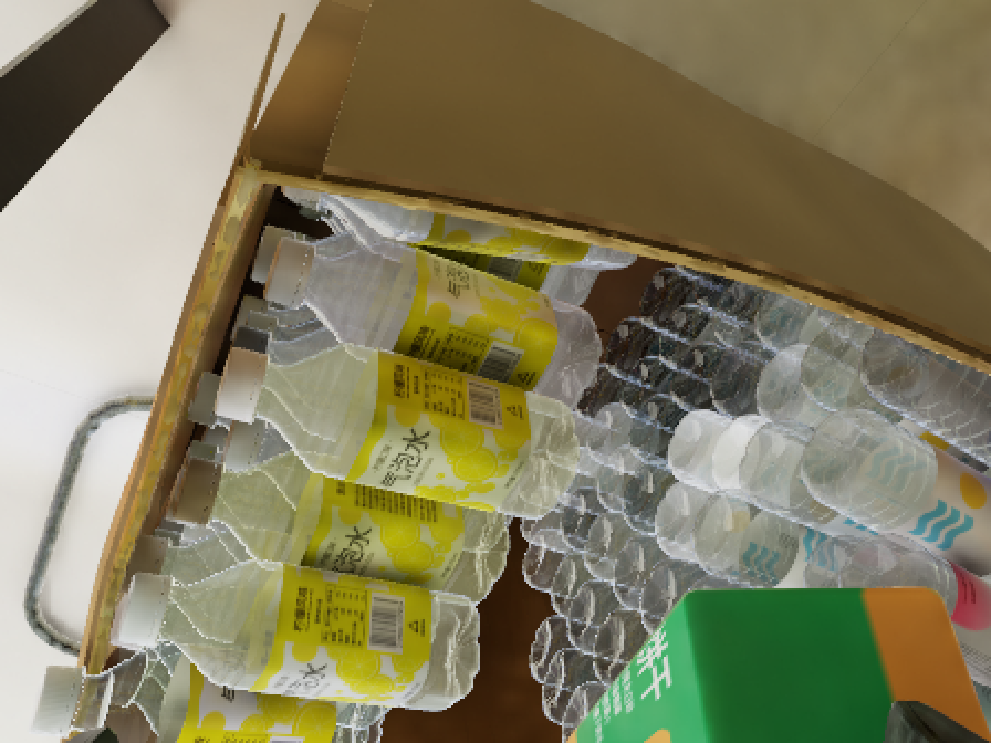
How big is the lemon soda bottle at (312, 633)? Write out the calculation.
Physical size: about 16.7 cm
Edges: (124, 606), (479, 657)
Size in the image = sqrt((479 - 124)^2 + (657 - 606)^2) = 359 px
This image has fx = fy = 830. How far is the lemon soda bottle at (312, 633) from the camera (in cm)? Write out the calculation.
Distance from the camera = focal length * physical size / size in the image = 830 * 16.7 / 359 = 38.6 cm
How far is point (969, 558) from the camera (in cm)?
49.5
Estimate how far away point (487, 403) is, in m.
0.40
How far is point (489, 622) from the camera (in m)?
0.80
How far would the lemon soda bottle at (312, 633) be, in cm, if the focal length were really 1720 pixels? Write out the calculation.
Distance from the camera = focal length * physical size / size in the image = 1720 * 16.7 / 359 = 80.0 cm
